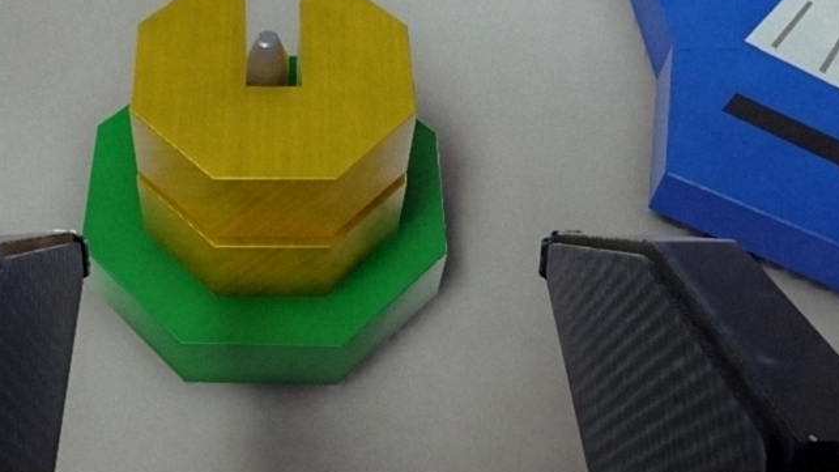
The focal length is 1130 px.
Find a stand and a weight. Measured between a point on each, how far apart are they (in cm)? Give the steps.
Stand: at (120, 249), depth ≈ 15.9 cm
Weight: at (243, 179), depth ≈ 13.5 cm
Offset in the image plane ≈ 2.1 cm
Depth offset = 15.9 - 13.5 = 2.4 cm
Straight-line distance = sqrt(offset in the image plane^2 + depth offset^2) = sqrt(2.1^2 + 2.4^2) = 3.2 cm
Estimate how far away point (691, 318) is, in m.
0.074
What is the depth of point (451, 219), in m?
0.178
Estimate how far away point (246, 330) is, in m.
0.151
